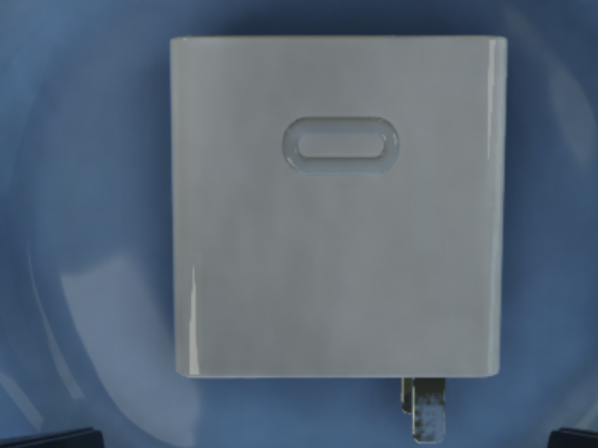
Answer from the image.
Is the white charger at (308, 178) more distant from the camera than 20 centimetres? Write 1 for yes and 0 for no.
0
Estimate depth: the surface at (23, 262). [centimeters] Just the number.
14.0
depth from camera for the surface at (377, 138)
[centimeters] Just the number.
11.0
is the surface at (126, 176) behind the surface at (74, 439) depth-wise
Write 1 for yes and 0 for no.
1
